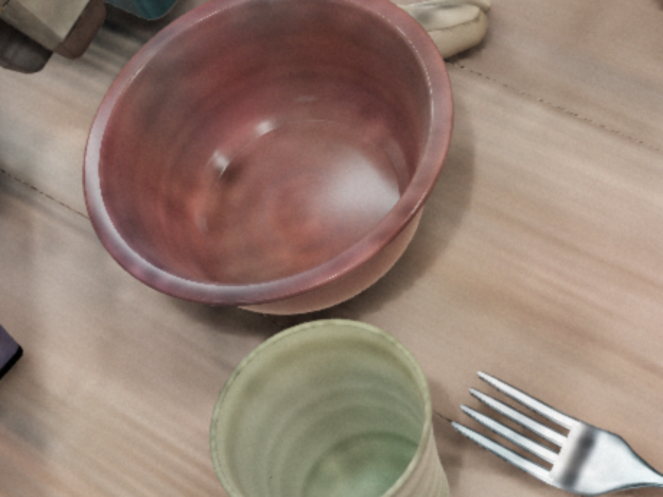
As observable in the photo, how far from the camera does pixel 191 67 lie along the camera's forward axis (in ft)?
2.386

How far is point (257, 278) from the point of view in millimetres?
712

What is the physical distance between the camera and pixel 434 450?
59.7 centimetres

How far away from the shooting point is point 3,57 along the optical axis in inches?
27.28

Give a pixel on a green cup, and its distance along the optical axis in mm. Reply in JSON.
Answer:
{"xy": [353, 473], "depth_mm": 656}

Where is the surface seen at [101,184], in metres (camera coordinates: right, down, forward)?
(-0.096, -0.027, 0.687)

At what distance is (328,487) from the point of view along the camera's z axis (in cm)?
65.5

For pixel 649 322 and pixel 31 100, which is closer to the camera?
pixel 649 322

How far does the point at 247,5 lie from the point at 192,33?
0.090ft

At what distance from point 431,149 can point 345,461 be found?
0.129m

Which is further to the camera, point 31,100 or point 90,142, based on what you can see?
point 31,100

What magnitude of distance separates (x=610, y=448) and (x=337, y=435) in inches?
4.17

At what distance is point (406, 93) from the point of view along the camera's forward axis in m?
0.693

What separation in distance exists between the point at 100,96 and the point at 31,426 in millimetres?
179

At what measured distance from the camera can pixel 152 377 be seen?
0.710 meters

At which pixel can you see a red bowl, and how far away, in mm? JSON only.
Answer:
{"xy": [263, 176], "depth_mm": 741}

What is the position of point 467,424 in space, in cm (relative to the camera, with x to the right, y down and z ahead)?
(5.4, 6.9, 65.6)

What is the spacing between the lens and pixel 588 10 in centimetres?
74.7
